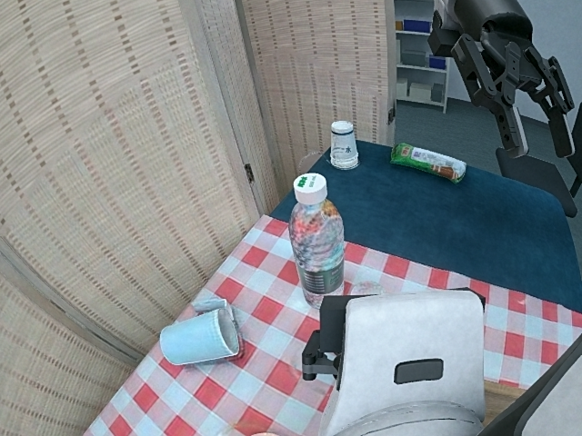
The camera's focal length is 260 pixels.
Determine whether the paper cup at (343, 128) or the light blue mug at (209, 330) is closer to the camera.
=> the light blue mug
Work out whether the surface at (386, 277) or the bottle at (318, 231) is the more distant one.
=> the surface at (386, 277)
Quick one: depth of the surface at (173, 86)?
=> 345 millimetres
For this photo, is the surface at (491, 415) or the surface at (255, 74) closer to the camera?
=> the surface at (491, 415)
What depth would a depth sensor at the camera report for the surface at (109, 330)?
=> 469 millimetres
Estimate how far from the lens the surface at (472, 267) is.
=> 375 millimetres
